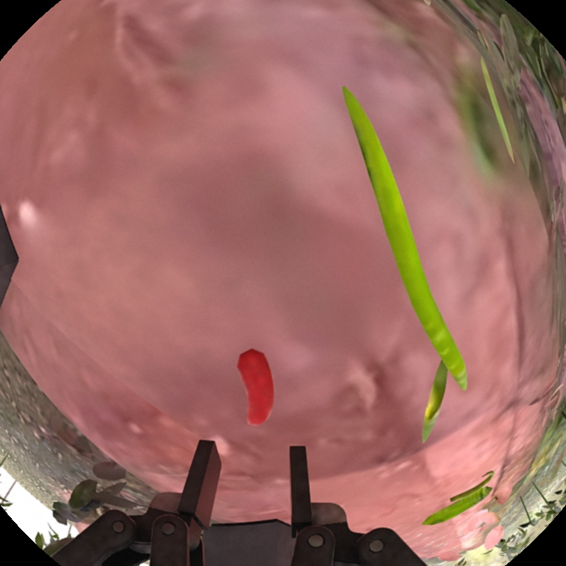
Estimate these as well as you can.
> the camera and the small red pepper @ column 251, row 365 more than 20 centimeters apart?
no
> Looking at this photo, is the surface at column 296, row 474 or the surface at column 401, row 234 farther from where the picture was taken?
surface at column 401, row 234
> Who is nearer to the camera, the surface at column 372, row 166 or the surface at column 299, row 473?
surface at column 299, row 473
> Tell which is farther away: the surface at column 202, row 443 or the surface at column 408, row 264.
surface at column 408, row 264
> What depth does the camera see the surface at column 217, row 468 at (cm)?
8.8
